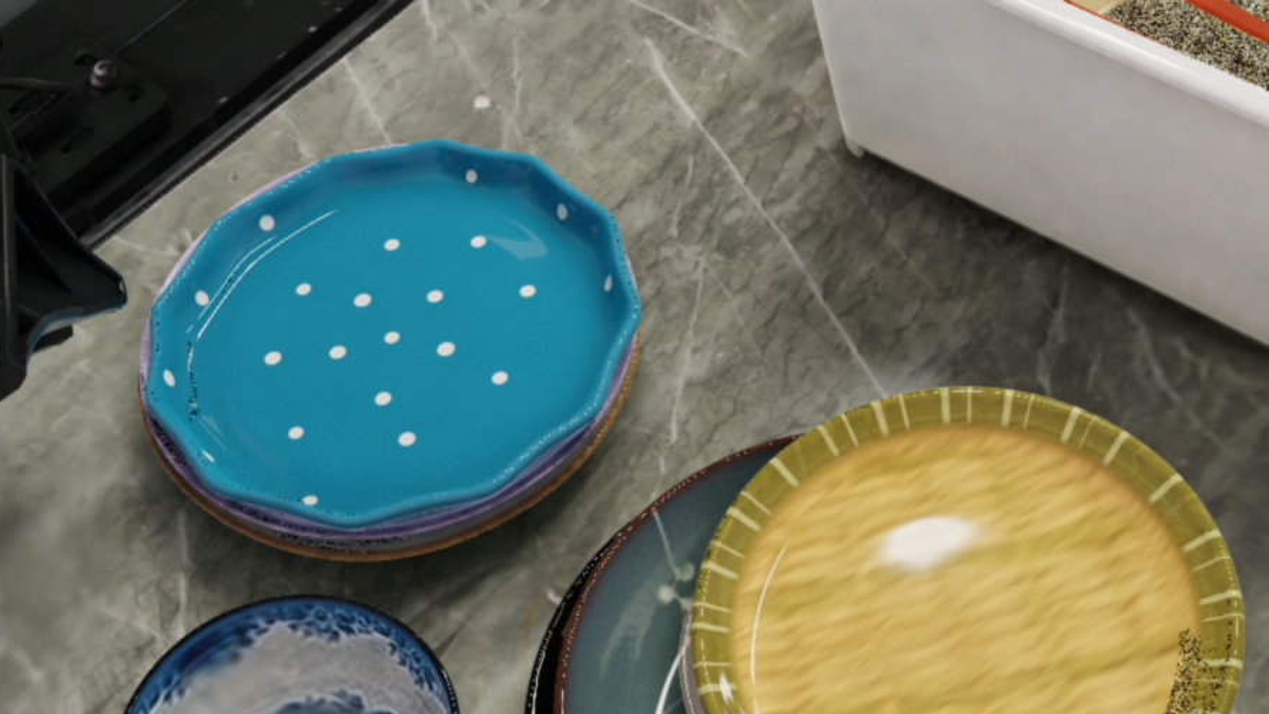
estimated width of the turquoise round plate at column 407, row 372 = 19.6cm
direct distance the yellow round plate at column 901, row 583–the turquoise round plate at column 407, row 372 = 21.8cm
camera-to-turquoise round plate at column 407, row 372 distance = 79.9cm
